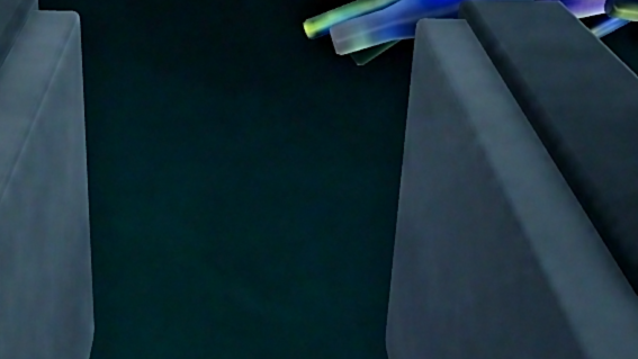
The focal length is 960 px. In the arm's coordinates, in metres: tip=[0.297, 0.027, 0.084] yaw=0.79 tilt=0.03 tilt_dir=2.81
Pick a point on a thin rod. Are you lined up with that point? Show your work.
Thin rod: pixel (405, 18)
Where the gripper would land: (244, 15)
Gap right in the picture ≈ 0.014 m
Gap up in the picture ≈ 0.004 m
Picture right, in the arm's axes = (cos(yaw), sin(yaw)) = (cos(0.79), sin(0.79)) = (0.704, 0.710)
Picture up, in the arm's axes = (-sin(yaw), cos(yaw)) = (-0.710, 0.704)
Move = gap right * picture right + gap up * picture up = 0.014 * (0.704, 0.710) + 0.004 * (-0.710, 0.704) = (0.007, 0.013) m
Target = tip + move = (0.297, 0.027) + (0.007, 0.013) = (0.304, 0.040) m
Length of the move = sqrt(0.007^2 + 0.013^2) = 0.015 m
Lined up (within 0.02 m)? 0.015 < 0.02, so yes
